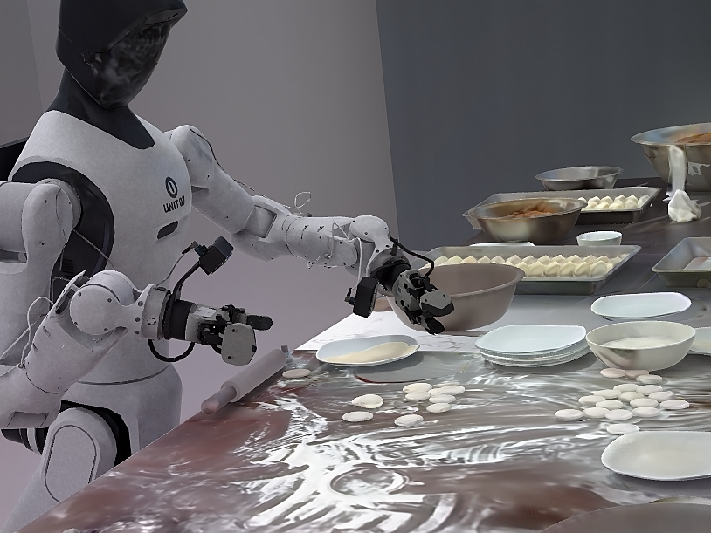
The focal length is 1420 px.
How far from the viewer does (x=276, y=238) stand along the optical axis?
111.52 inches

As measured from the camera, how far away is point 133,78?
2371mm

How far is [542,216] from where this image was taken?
343.1 cm

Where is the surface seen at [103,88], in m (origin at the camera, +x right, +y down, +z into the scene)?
(-0.420, -0.297, 2.368)

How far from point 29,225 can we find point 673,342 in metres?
1.073

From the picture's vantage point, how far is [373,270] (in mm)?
2614

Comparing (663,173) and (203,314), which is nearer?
(203,314)

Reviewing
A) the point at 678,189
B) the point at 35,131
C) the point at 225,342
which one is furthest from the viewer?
the point at 678,189

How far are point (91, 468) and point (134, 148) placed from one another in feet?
1.887

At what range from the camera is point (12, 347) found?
2234mm

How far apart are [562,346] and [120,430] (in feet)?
2.592

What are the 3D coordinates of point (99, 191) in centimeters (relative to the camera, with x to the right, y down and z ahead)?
(-42.1, -12.3, 233.3)

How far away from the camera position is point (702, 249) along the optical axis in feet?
10.341

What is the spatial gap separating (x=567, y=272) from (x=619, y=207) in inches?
30.89

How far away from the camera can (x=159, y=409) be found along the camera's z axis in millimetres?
2530

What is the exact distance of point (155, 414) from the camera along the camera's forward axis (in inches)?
99.33

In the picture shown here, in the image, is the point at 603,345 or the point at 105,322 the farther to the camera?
the point at 603,345

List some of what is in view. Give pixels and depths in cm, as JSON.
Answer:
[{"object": "dumpling", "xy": [584, 267], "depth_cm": 307.4}, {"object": "empty white plate", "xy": [672, 301], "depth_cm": 275.2}, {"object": "steel bowl", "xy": [544, 218], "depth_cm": 344.7}]
